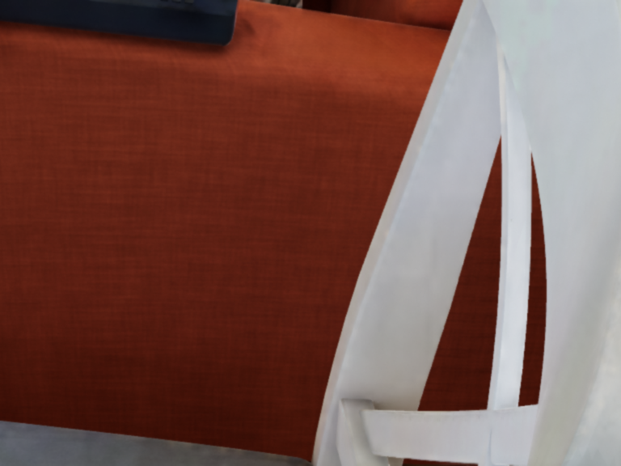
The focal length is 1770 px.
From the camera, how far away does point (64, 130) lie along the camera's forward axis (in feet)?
3.669

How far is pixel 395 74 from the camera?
1.084 meters

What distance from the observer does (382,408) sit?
3.278 ft

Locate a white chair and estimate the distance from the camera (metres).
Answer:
(598, 348), 0.510 metres

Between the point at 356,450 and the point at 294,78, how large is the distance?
243 mm

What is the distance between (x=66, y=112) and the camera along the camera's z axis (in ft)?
3.634

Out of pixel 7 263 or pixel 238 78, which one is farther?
pixel 7 263

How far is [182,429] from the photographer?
4.344 ft

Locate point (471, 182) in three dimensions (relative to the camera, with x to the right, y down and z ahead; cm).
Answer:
(8.1, -2.5, 89.3)

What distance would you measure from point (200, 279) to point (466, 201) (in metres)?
0.351

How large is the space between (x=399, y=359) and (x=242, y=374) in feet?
1.057

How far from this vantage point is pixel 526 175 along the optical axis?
78.7 centimetres

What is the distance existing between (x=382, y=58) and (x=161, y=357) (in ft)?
0.998

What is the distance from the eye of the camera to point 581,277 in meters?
0.594

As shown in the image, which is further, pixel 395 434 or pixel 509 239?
pixel 395 434

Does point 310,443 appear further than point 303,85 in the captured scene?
Yes

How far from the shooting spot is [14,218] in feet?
3.850

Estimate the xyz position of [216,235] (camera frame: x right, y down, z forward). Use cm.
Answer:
(-6.3, 0.2, 118.1)
